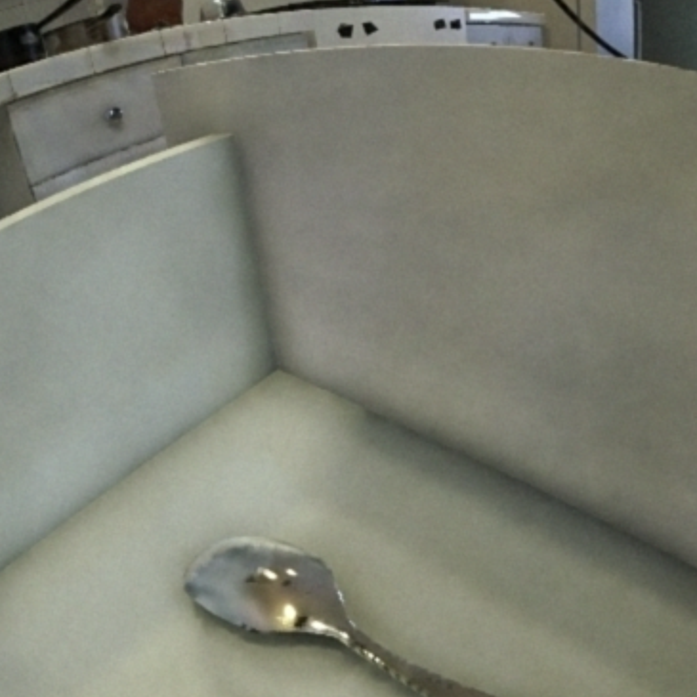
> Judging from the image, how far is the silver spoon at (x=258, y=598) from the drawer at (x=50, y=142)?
It's about 98.2 cm.
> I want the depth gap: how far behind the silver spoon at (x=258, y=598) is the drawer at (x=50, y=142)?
The drawer at (x=50, y=142) sits 73.1 cm further back.
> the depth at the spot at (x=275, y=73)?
15.5 cm from the camera.
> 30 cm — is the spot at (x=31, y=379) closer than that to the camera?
Yes.
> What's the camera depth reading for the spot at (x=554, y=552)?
Looks like 14.5 cm.
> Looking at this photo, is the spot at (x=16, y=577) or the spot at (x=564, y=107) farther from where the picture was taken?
The spot at (x=16, y=577) is deeper.
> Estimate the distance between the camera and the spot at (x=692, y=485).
12.7 cm or so.
